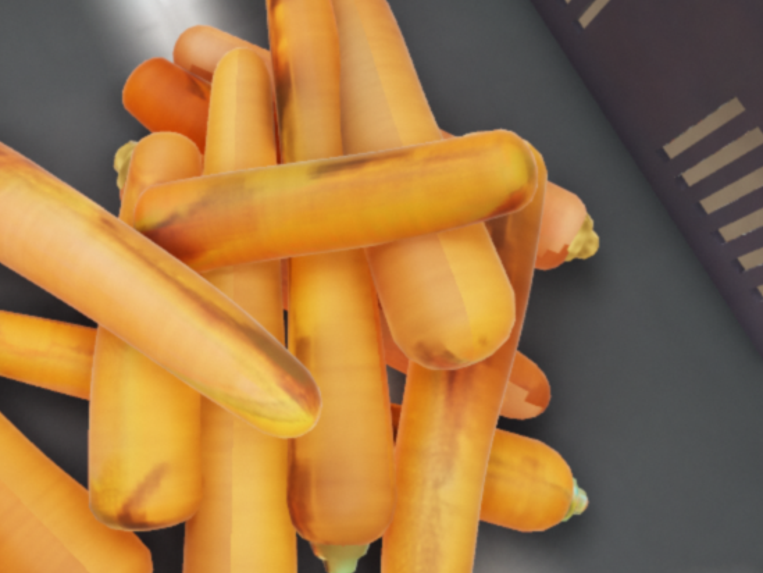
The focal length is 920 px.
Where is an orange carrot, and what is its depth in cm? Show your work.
Location: (77, 248)
Endpoints: (95, 321), (148, 239)
Span in pixels = sqrt((148 - 95)**2 + (321 - 239)**2) = 98 px
Real span ~ 3.0 cm
Distance from the camera = focal length * real span / span in pixels = 920 * 3.0 / 98 = 28.2 cm
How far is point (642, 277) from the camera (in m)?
0.40
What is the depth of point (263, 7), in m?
0.42
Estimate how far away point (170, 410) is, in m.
0.30
